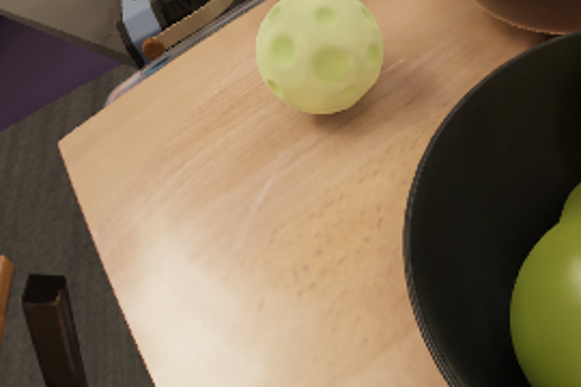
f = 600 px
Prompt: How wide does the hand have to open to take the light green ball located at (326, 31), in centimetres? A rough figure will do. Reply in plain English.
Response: Roughly 6 centimeters.

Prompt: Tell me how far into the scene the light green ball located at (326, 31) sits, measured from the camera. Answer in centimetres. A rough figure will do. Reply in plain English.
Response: The depth is 26 centimeters.

